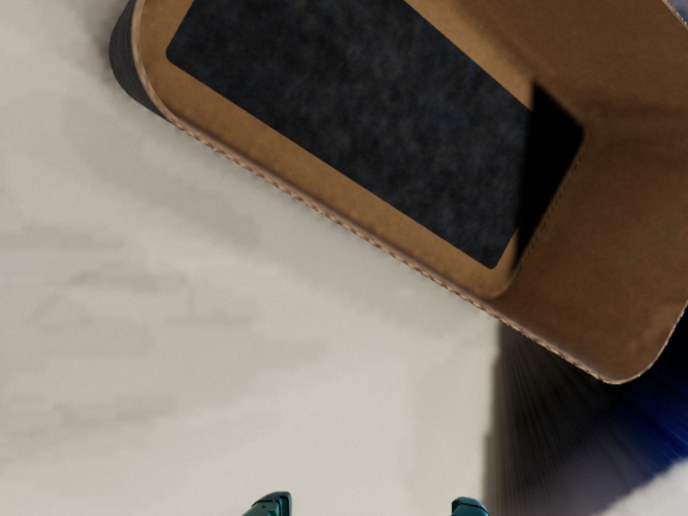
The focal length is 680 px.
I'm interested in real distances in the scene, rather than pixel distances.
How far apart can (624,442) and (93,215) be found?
1.190 feet

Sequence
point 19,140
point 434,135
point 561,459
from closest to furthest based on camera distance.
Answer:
1. point 19,140
2. point 434,135
3. point 561,459

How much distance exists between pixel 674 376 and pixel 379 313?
0.242 m

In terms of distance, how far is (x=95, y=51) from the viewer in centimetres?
25.4

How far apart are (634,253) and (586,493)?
19.7 cm

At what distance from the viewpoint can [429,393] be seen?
1.194 feet

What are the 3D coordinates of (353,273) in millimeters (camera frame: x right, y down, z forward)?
(5, 7, 326)

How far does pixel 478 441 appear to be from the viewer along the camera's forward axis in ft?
1.274

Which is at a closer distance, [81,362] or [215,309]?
[81,362]

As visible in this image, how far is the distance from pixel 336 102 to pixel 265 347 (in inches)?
4.53

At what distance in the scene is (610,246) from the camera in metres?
0.333

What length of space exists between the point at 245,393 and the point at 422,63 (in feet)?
0.564

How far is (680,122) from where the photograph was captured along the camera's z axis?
318mm

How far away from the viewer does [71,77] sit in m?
0.253

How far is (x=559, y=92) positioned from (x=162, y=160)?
203 mm

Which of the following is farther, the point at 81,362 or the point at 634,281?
the point at 634,281

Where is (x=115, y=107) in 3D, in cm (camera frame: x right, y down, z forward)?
(-8.8, -5.8, 26.2)

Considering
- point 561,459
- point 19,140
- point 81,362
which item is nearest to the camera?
point 19,140

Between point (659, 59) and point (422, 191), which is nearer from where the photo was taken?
point (659, 59)

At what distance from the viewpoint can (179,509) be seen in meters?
0.313

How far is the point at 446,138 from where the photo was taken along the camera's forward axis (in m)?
0.327

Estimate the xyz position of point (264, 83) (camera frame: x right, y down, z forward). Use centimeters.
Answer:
(-3.3, -7.2, 28.2)

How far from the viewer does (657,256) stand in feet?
1.025
